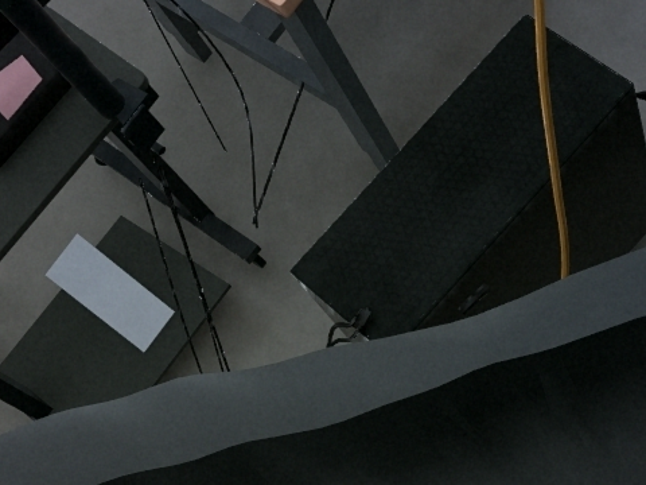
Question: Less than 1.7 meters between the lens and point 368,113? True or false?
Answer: False.

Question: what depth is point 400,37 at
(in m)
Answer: Approximately 3.01 meters.

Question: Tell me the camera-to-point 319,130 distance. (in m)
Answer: Approximately 2.98 meters.

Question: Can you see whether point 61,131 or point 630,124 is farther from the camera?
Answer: Point 630,124.

